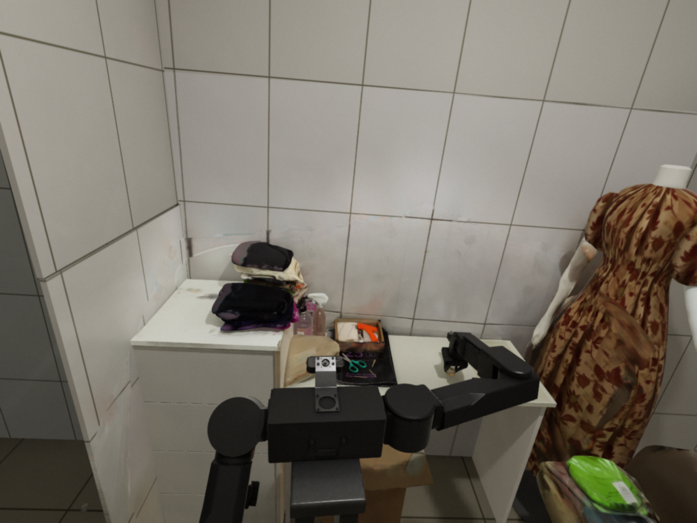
How far back from the lens is the dark purple garment at pixel <274, 324>? (Unit: centimeters)
=> 123
Compute the depth of the charcoal folded garment at pixel <261, 260> in camera coordinates. (Unit: centimeters)
=> 137
When you look at this picture and think about how far things are from the camera, which would you say is nearer, the brown cardboard box at pixel <342, 344> or the black garment at pixel <246, 293>?
=> black garment
